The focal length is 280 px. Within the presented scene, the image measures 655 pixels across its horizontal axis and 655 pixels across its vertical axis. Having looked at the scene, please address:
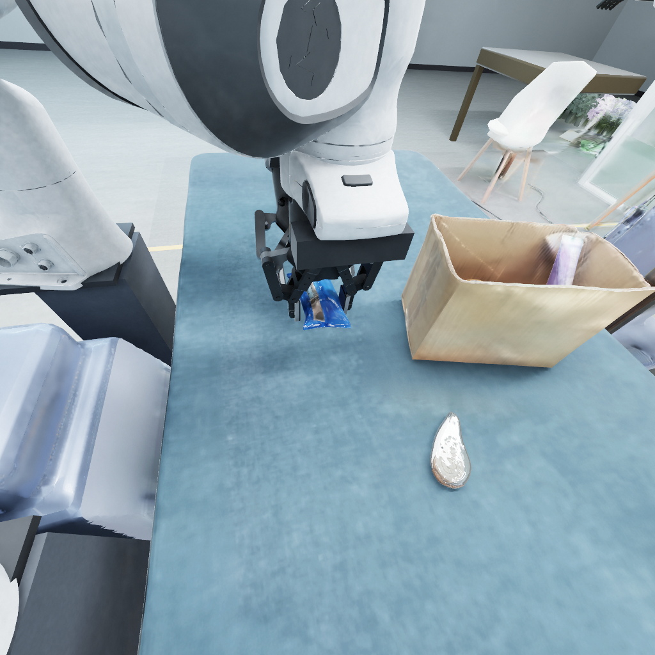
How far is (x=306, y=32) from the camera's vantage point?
0.105 meters

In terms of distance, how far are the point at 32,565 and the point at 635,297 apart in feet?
2.184

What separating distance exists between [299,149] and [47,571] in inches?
17.09

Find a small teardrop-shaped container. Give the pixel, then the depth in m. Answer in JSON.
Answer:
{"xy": [448, 442], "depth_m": 0.339}

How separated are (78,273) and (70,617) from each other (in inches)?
17.24

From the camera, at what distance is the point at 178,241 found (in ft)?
5.670

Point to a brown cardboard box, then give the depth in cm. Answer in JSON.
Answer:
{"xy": [498, 316], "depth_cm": 34.7}

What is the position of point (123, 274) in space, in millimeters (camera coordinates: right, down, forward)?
(-353, -91, 492)

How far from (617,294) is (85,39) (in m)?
0.476

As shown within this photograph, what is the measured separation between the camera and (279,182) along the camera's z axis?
1.158 feet

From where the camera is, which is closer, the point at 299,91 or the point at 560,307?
the point at 299,91

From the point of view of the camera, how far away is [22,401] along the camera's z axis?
0.324 metres

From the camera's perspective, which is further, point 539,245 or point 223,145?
point 539,245

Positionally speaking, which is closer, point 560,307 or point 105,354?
point 560,307

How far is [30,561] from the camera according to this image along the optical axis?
0.259 m

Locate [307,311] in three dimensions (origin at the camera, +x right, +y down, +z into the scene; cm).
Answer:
(-2.5, -2.0, 35.4)

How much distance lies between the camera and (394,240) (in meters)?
0.216

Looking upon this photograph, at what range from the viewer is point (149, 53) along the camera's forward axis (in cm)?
10.1

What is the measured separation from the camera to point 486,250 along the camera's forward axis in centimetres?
42.7
